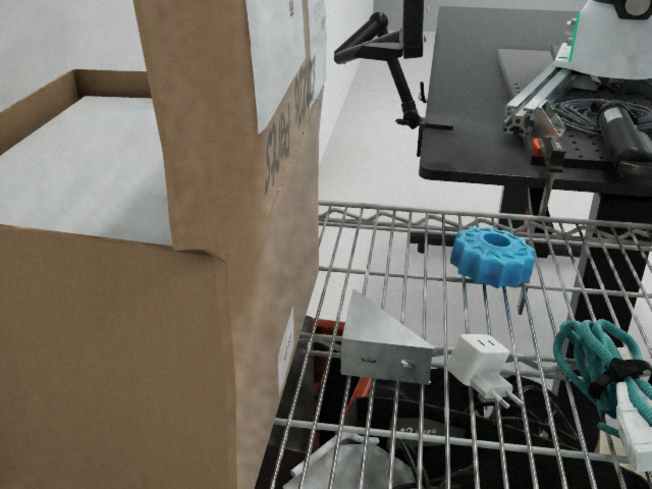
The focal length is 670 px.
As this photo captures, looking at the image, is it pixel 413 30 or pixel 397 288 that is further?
pixel 397 288

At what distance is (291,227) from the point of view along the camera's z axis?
1.630 feet

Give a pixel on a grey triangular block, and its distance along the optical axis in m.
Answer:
(362, 350), 0.543 m

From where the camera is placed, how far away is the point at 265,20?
0.315 meters

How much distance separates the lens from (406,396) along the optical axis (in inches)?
38.65

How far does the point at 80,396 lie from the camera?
38.4cm

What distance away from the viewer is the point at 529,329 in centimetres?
177.9

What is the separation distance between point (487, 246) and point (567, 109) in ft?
1.352

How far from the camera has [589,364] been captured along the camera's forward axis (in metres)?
0.526

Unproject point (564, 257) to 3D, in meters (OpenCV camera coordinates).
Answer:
(0.760, 0.040, 2.115)

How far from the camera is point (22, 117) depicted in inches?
21.03

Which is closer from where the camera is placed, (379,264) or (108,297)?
(108,297)

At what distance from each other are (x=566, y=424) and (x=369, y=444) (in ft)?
0.664

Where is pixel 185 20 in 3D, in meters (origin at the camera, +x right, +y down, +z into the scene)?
(-0.055, -0.087, 0.260)

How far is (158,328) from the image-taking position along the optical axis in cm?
34.7

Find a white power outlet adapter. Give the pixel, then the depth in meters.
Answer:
(464, 362), 0.532 meters

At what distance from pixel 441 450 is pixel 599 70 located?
0.668 meters

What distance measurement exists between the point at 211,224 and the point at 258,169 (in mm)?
39

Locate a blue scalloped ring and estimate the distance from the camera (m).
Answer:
(471,258), 0.668 m

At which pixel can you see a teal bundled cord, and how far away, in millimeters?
(638, 396), 464 millimeters

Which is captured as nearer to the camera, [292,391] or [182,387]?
[182,387]
